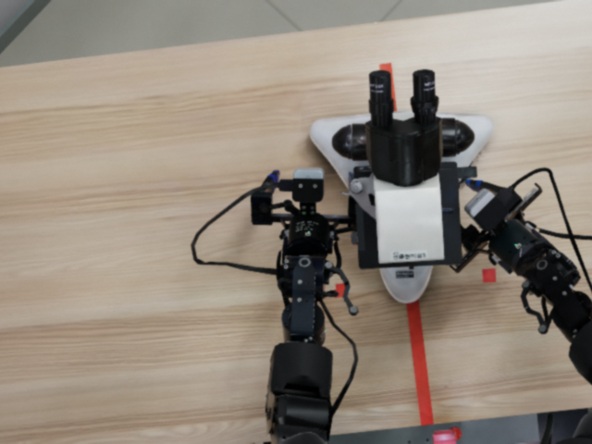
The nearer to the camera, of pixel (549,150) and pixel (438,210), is pixel (438,210).
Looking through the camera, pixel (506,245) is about 2.21 m away.
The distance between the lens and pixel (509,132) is 2.40 m.
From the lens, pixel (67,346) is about 2.41 m away.
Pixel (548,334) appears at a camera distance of 2.37 m.
